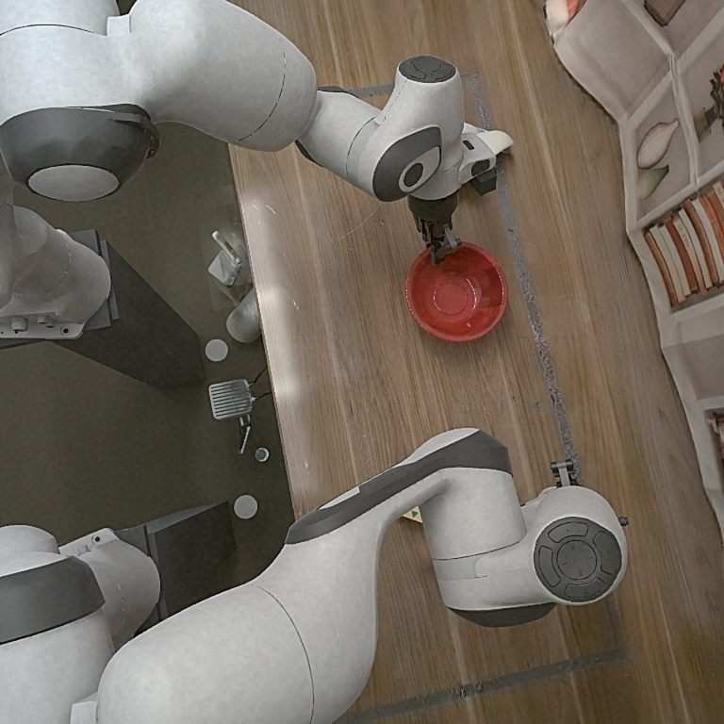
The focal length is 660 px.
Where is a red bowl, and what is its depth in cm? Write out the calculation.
Location: (474, 274)
Endpoints: (406, 301), (507, 284)
Span in the image = √((507 - 406)² + (301 - 284)²) = 102 px
Real span ≈ 16.5 cm
Distance = focal length × real span / span in the image = 660 × 16.5 / 102 = 106.8 cm
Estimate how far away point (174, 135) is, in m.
2.077
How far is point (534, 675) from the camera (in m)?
1.072
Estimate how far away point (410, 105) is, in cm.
77.8
